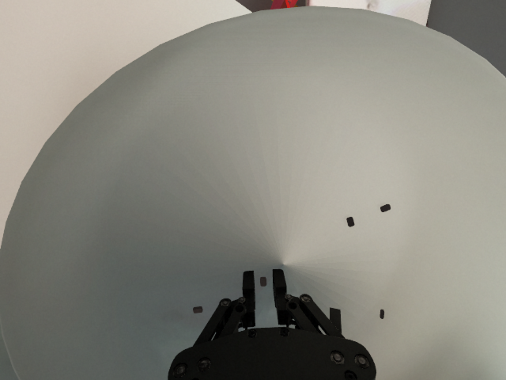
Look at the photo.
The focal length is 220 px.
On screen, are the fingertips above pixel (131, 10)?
No.
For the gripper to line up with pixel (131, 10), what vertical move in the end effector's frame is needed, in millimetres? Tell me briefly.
About 207 mm up.
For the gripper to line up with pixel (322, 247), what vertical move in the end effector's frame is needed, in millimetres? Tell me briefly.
About 23 mm up.
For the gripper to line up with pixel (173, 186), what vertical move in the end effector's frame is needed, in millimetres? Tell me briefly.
About 71 mm up.
